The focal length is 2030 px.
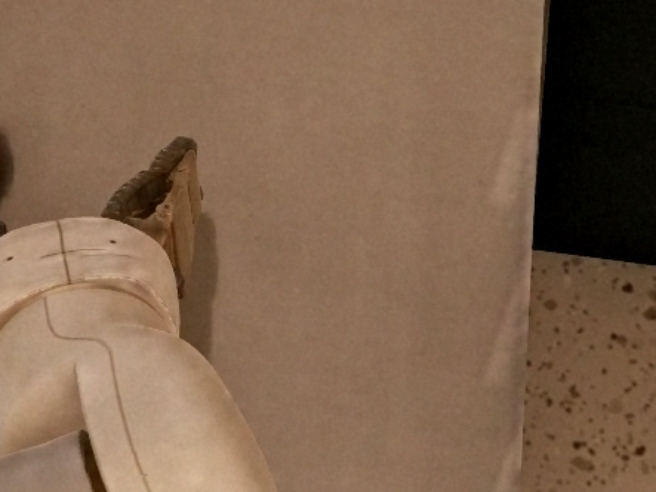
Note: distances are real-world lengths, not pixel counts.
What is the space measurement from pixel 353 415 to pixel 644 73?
64.5cm

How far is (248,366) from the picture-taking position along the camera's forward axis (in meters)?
1.090

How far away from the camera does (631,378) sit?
2006mm

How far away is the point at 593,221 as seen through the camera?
194.4 cm

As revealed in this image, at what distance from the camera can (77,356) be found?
773 millimetres

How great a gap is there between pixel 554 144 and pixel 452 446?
75.1cm

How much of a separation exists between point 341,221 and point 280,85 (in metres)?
0.085

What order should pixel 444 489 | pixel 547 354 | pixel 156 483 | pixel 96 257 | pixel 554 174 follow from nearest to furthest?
pixel 156 483 → pixel 96 257 → pixel 444 489 → pixel 554 174 → pixel 547 354

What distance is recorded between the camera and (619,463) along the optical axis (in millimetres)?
1982

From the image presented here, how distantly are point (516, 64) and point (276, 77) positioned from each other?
13.7 centimetres

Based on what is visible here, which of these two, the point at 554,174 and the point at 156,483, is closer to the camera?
the point at 156,483

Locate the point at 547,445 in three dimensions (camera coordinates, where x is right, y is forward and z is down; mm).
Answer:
(213, 1978, 193)

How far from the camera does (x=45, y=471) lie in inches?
28.51

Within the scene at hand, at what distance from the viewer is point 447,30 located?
115.6 cm

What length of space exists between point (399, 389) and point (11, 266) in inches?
12.56

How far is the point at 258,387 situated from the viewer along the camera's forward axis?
1.088 meters

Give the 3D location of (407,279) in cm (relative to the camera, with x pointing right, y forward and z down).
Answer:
(4.4, 111.4, 1.8)

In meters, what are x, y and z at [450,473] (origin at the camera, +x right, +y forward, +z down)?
(0.066, 1.088, 0.121)

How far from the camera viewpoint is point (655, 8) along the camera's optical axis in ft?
4.975

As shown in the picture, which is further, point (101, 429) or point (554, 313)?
point (554, 313)

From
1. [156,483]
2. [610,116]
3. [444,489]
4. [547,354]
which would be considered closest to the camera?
[156,483]

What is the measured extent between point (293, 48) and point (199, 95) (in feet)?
0.200

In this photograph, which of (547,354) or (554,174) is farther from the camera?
(547,354)
